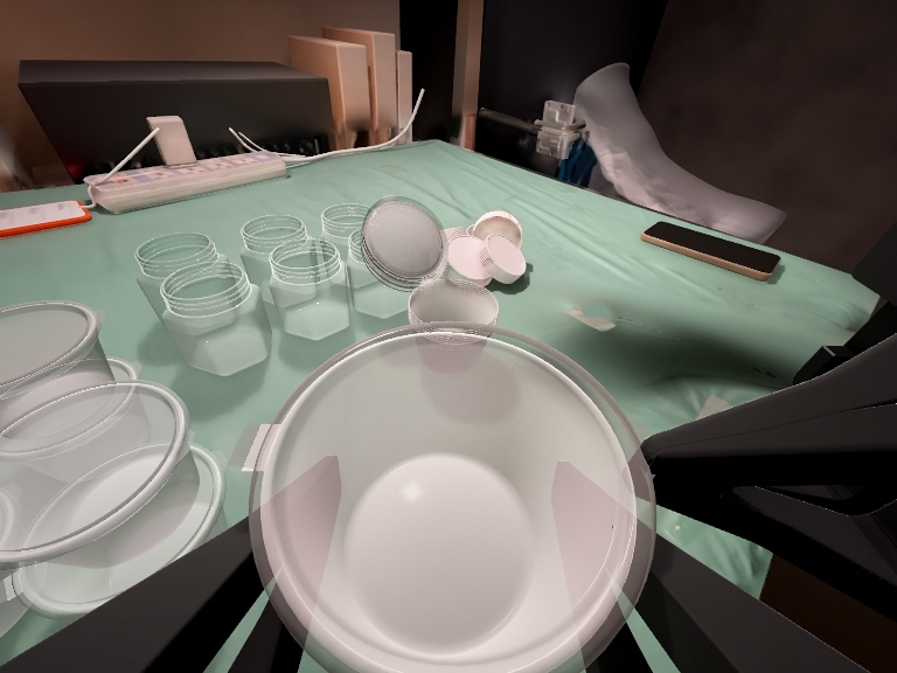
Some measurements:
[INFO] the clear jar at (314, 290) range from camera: 287 mm
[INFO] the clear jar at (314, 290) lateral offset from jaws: 105 mm left
